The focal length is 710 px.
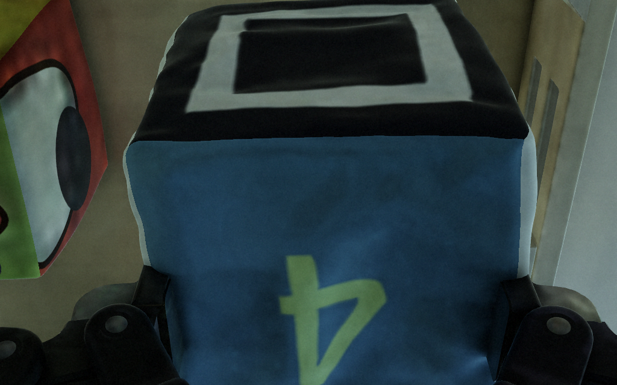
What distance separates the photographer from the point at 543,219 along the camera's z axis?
0.247m

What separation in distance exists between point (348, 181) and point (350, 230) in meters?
0.010

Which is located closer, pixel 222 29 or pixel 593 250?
pixel 222 29

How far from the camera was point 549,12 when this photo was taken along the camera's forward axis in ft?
0.785

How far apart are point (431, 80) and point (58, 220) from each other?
0.473ft

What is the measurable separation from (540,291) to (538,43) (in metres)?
0.133

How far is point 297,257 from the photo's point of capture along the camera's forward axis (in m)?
0.139

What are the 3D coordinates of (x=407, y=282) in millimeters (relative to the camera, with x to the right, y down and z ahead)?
(21, 19, 147)

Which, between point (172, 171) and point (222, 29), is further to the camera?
point (222, 29)

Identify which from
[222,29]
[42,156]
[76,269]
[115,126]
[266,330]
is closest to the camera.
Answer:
[266,330]

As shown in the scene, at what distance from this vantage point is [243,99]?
0.140 meters

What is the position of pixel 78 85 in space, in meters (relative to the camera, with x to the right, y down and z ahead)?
(-0.081, -0.038, 0.250)

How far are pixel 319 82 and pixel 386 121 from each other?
2.2cm

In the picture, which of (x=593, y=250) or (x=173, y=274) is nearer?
(x=173, y=274)

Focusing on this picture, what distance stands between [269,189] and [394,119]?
27 millimetres

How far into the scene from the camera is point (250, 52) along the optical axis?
0.159 meters

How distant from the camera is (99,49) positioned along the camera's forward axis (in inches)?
10.43

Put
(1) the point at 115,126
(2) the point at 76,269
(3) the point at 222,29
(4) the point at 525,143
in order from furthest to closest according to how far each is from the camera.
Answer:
(2) the point at 76,269 > (1) the point at 115,126 > (3) the point at 222,29 > (4) the point at 525,143

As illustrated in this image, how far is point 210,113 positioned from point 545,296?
76mm

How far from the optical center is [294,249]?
5.43 inches

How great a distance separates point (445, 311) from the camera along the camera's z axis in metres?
0.150

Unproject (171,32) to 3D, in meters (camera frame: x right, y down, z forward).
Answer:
(-0.051, -0.059, 0.262)

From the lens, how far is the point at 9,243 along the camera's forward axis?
0.717 feet
